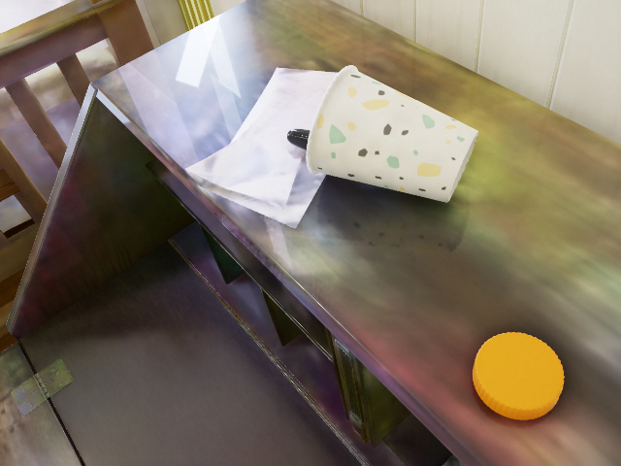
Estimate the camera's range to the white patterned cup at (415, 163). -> 40.4 centimetres
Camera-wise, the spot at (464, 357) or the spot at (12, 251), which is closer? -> The spot at (464, 357)
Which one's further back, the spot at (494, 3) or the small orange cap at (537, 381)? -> The spot at (494, 3)
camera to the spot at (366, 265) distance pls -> 41.6 centimetres
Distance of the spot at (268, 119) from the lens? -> 52.6 centimetres
